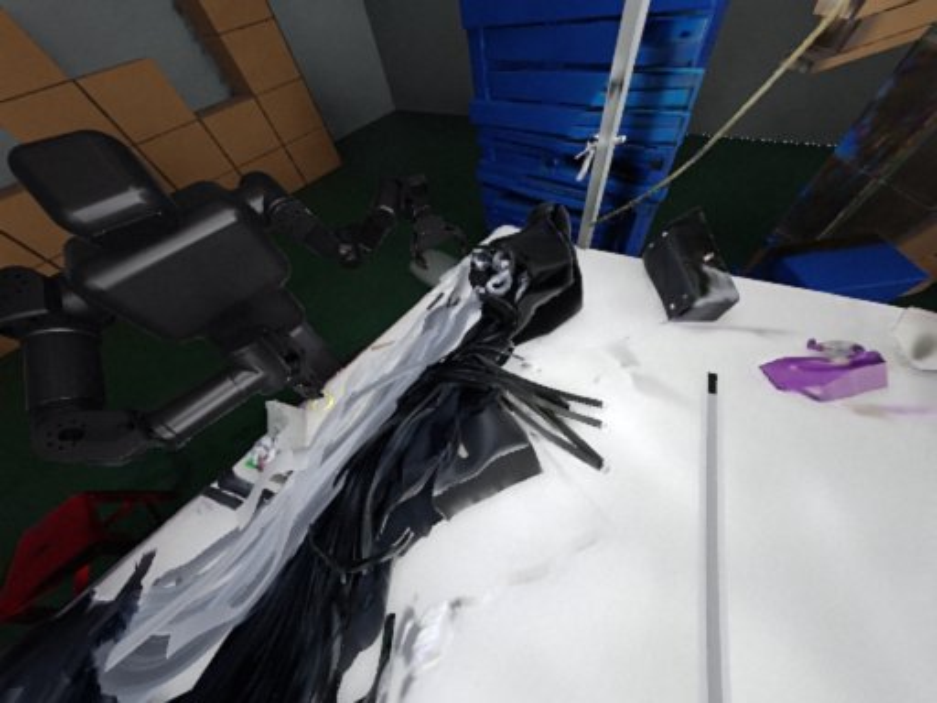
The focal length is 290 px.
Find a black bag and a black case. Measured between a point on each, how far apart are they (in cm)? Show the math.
Black bag: pixel (562, 286), depth ≈ 80.7 cm
Black case: pixel (687, 275), depth ≈ 77.0 cm
Gap across the image ≈ 31.8 cm
Depth gap = 80.7 - 77.0 = 3.7 cm
Total distance = √(gap across the image² + depth gap²) = √(31.8² + 3.7²) = 32.0 cm
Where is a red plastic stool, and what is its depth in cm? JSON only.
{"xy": [66, 539], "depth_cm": 108.6}
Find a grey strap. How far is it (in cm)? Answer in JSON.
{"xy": [707, 603], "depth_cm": 49.6}
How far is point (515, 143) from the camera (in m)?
1.41
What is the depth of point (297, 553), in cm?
61.7
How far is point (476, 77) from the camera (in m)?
1.34
